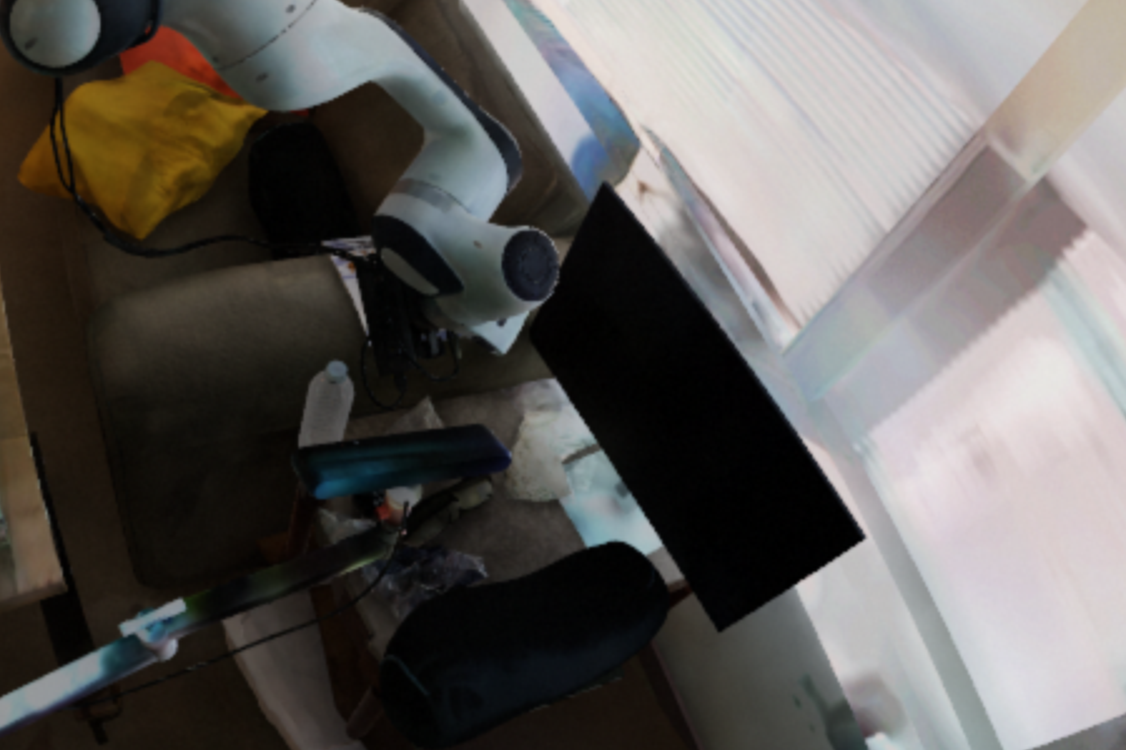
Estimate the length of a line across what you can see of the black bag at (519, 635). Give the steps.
Real span ≈ 17.0 cm
Opposite edges: (494, 581), (550, 701)
Span in pixels = √((550 - 494)² + (701 - 581)²) = 132 px
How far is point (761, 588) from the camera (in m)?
1.064
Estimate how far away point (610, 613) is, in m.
1.066
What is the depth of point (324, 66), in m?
0.573
